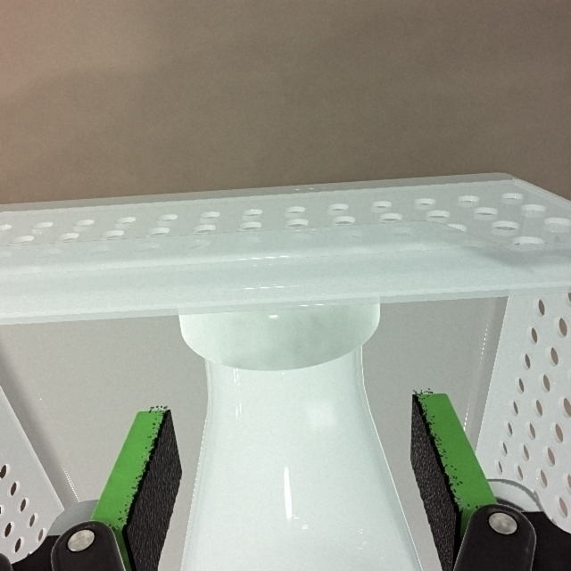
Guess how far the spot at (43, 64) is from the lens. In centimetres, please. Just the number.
14.1
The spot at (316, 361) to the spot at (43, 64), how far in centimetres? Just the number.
10.7
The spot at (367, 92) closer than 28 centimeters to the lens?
yes
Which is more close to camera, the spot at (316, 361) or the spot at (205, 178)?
spot at (316, 361)
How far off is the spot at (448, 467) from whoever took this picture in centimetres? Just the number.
11.7
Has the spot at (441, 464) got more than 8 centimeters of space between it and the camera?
yes
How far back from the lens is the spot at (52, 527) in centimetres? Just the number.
11.4
